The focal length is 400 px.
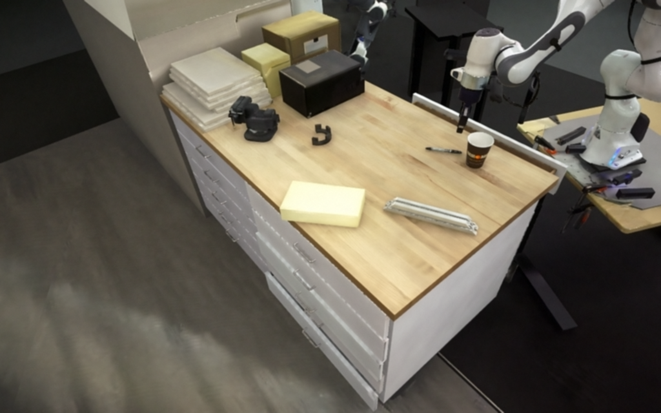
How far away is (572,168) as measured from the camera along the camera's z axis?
1.566 metres

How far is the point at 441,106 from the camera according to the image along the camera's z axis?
183.1 centimetres

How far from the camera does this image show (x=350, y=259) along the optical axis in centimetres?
118.4

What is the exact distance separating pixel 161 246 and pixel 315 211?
1538 mm

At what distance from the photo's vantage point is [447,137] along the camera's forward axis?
62.46 inches

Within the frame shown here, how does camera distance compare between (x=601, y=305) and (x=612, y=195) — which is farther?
(x=601, y=305)

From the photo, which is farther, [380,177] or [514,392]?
[514,392]

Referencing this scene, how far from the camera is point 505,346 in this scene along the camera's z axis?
1.866 m

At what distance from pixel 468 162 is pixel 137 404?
68.32 inches

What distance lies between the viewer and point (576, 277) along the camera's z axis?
211.2 cm

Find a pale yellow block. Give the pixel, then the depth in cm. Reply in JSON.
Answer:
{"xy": [326, 201], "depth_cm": 128.6}

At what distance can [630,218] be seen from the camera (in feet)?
4.520

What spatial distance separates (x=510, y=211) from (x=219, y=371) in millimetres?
1444

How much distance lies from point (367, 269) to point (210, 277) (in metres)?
1.354

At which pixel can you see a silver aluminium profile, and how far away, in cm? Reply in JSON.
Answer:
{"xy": [417, 211], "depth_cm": 125.9}

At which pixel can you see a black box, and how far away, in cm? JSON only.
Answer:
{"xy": [334, 83], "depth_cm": 171.7}

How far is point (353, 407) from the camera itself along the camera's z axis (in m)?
1.711

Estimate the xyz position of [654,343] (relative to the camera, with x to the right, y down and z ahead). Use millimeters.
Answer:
(1495, 633, 1840)

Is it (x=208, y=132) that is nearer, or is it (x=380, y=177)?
(x=380, y=177)

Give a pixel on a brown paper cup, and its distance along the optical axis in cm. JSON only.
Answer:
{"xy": [474, 147], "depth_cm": 137.6}

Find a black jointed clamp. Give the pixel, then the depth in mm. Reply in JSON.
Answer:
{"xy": [258, 124], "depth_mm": 1611}

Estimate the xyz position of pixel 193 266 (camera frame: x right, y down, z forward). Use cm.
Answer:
(-79.0, 34.8, 229.6)
